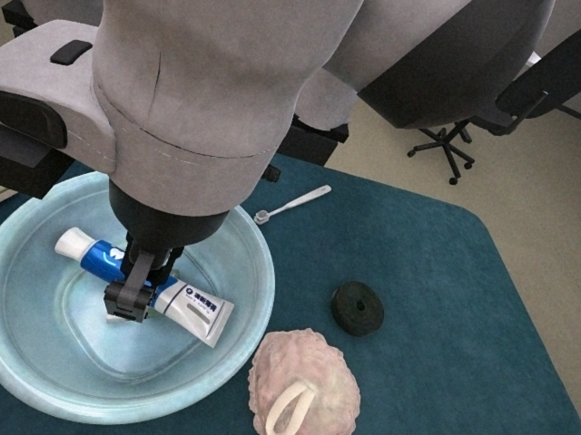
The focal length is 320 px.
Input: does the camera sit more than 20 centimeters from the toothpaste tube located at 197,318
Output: Yes
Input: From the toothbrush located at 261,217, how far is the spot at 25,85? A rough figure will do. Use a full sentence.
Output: The actual distance between the toothbrush located at 261,217 and the spot at 25,85 is close to 38 centimeters.
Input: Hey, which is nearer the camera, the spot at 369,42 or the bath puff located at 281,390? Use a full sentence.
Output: From the camera's viewpoint, the closer of the spot at 369,42 and the bath puff located at 281,390 is the spot at 369,42.
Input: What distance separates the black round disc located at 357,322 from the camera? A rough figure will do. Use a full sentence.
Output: The black round disc located at 357,322 is at a depth of 45 centimeters.
